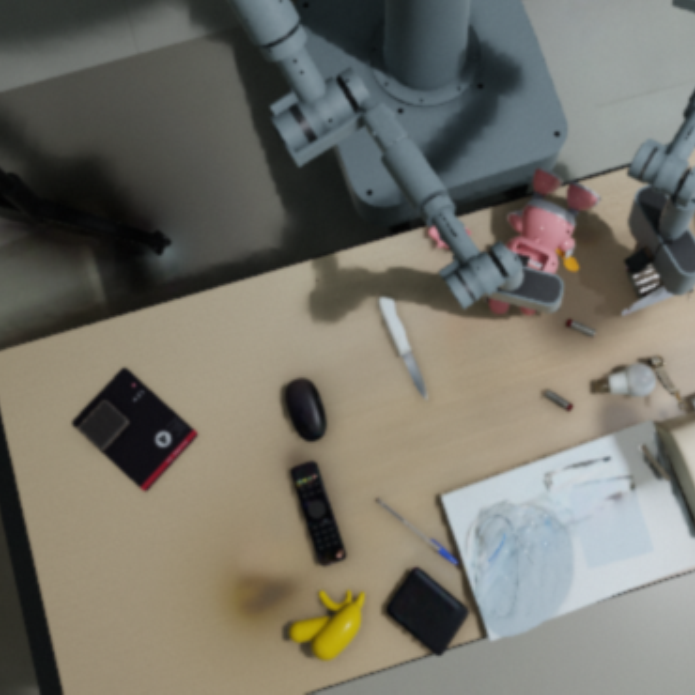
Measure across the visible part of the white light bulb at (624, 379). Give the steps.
True span: about 9.0 cm
Edges: (597, 379), (655, 379)
Span in pixels = 655 - 597 = 58 px
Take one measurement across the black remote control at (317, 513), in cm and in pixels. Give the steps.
True span: about 16.4 cm
Edges: (301, 464), (334, 563)
Span in pixels = sqrt((334 - 301)^2 + (563 - 464)^2) = 104 px
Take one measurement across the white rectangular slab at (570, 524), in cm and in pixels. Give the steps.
True span: about 23.3 cm
Edges: (546, 458), (598, 601)
Span in pixels = sqrt((598 - 546)^2 + (601 - 458)^2) = 152 px
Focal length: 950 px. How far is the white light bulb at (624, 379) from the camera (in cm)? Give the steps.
Depth = focal length * true span / span in pixels = 950 * 9.0 / 58 = 147.4 cm
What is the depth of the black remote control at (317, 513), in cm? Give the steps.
Depth = focal length * true span / span in pixels = 950 * 16.4 / 104 = 149.8 cm
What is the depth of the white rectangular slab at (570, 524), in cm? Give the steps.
Depth = focal length * true span / span in pixels = 950 * 23.3 / 152 = 145.6 cm
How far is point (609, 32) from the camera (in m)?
2.510
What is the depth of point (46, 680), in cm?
147.2
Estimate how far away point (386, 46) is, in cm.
202.8
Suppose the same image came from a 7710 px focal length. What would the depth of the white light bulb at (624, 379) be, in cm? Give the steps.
Depth = focal length * true span / span in pixels = 7710 * 9.0 / 58 = 1196.4 cm
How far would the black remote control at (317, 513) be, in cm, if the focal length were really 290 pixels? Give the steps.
Depth = focal length * true span / span in pixels = 290 * 16.4 / 104 = 45.7 cm
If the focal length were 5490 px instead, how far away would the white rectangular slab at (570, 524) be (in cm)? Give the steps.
Depth = focal length * true span / span in pixels = 5490 * 23.3 / 152 = 841.6 cm
